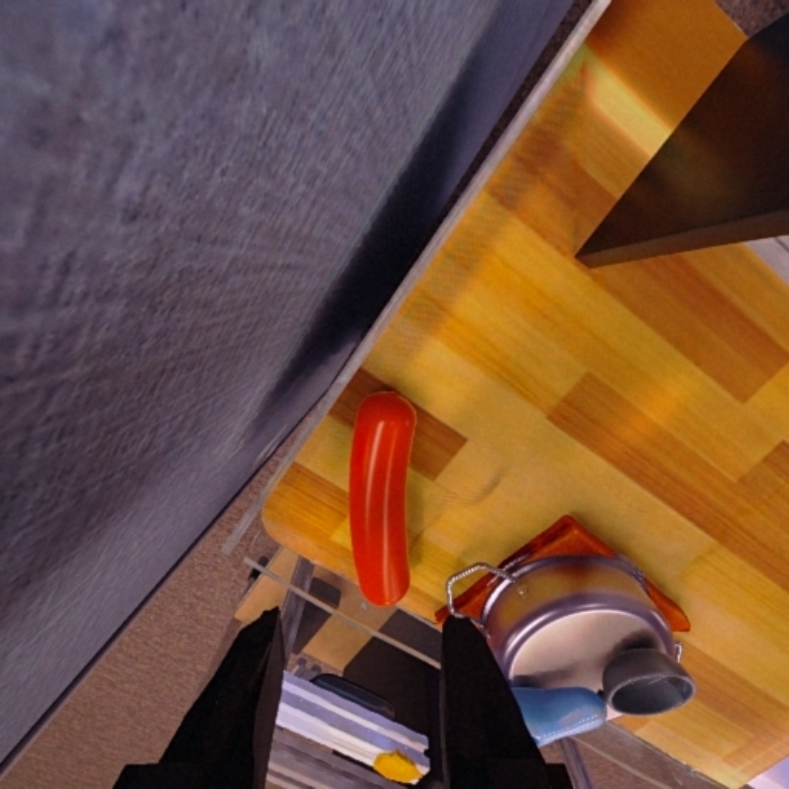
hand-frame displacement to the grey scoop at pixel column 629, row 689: Right by 12 centimeters, then down by 8 centimeters, then forward by 4 centimeters.
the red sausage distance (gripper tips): 6 centimeters.
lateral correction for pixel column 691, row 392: Right.
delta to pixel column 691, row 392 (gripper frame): Right by 15 centimeters, then up by 5 centimeters, then forward by 9 centimeters.
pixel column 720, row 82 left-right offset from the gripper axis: Right by 13 centimeters.
